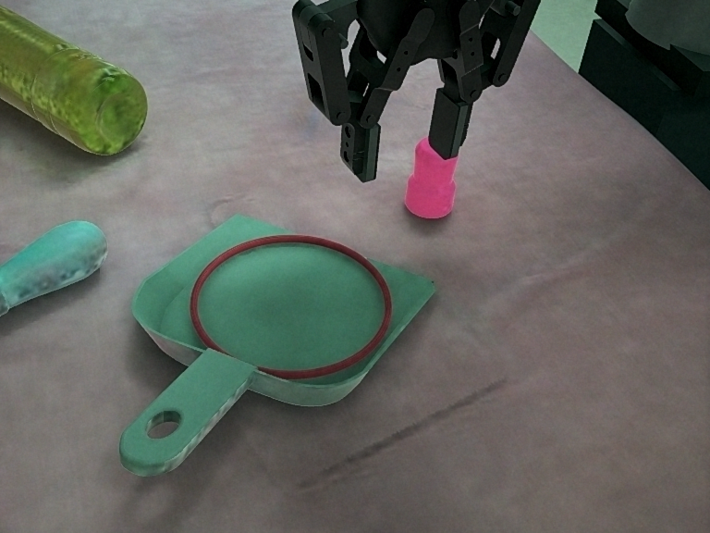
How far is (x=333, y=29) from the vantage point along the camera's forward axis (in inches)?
13.90

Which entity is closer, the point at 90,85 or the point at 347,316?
the point at 347,316

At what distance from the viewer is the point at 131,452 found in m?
0.325

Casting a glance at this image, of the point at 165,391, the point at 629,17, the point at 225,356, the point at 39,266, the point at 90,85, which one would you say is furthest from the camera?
the point at 629,17

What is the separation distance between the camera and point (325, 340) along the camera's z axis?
42.9 cm

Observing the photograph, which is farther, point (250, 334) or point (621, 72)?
point (621, 72)

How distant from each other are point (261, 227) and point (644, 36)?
42.1cm

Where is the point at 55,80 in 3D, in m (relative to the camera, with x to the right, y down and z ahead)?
(-0.199, -0.123, 0.514)

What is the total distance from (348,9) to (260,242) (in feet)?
0.552

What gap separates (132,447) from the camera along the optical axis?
0.327 metres

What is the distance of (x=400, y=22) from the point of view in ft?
1.218

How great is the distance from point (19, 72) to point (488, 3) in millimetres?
328

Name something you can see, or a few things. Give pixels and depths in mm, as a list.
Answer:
- turquoise toy hammer (56, 255): 426 mm
- red ring (330, 243): 481 mm
- small pink cylinder (428, 197): 504 mm
- bottle (55, 94): 512 mm

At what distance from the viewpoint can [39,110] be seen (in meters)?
0.525

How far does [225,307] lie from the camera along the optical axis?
442mm

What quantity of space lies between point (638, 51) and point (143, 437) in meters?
0.596

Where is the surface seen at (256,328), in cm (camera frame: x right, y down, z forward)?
(-5.5, 3.4, 43.2)

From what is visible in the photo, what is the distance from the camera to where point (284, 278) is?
1.520 feet
